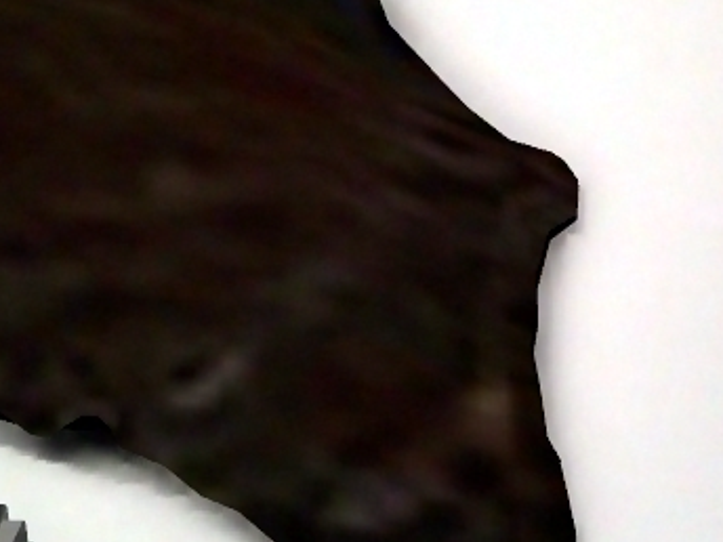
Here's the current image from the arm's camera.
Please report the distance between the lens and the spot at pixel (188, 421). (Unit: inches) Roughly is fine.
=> From the viewpoint of this photo, the spot at pixel (188, 421) is 7 inches away.
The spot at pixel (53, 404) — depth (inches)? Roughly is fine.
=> As far as I can tell, the spot at pixel (53, 404) is 7 inches from the camera.
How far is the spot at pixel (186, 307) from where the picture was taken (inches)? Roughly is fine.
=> Relative to the camera, the spot at pixel (186, 307) sits at a depth of 8 inches.
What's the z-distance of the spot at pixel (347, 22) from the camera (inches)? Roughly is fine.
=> The spot at pixel (347, 22) sits 8 inches from the camera.
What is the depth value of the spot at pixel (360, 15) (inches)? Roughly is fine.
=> As far as I can tell, the spot at pixel (360, 15) is 8 inches from the camera.
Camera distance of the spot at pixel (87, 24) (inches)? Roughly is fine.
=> The distance from the camera to the spot at pixel (87, 24) is 8 inches.
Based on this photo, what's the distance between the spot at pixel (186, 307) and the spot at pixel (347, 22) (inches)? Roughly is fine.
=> The direct distance between the spot at pixel (186, 307) and the spot at pixel (347, 22) works out to 2 inches.
